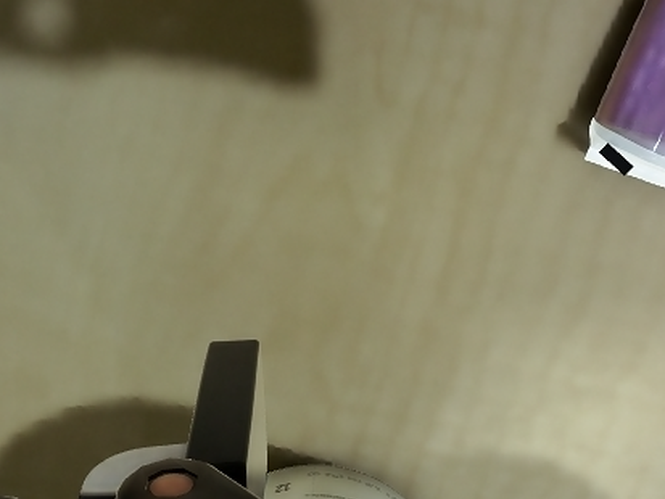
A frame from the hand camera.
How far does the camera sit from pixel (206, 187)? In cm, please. About 29.7 cm.
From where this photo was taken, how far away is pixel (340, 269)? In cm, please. It's roughly 30.4 cm from the lens.
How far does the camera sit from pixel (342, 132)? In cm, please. Its depth is about 29.1 cm.
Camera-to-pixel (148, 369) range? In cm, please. It's about 31.7 cm away.
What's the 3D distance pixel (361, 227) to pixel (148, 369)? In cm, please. The distance is about 7.6 cm.
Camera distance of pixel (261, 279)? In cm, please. It's 30.6 cm away.
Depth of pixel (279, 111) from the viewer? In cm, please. Depth: 28.9 cm.
